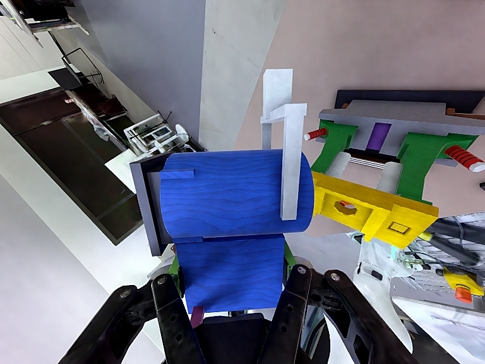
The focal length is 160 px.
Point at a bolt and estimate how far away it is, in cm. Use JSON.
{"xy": [460, 152], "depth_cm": 23.1}
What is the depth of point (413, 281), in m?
0.786
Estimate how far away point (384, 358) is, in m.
0.062
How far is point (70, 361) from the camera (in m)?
0.064
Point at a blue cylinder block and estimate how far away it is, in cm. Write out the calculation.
Pixel: (239, 218)
Endpoints: (143, 220), (312, 178)
Apparent span = √((312 − 143)² + (220 − 178)²) = 174 px
Real span ≈ 10.1 cm
Depth = focal length × real span / apparent span = 160 × 10.1 / 174 = 9.3 cm
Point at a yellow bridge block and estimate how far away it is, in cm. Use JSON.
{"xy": [375, 219], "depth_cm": 17.9}
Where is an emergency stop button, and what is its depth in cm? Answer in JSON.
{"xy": [460, 280], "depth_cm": 57.0}
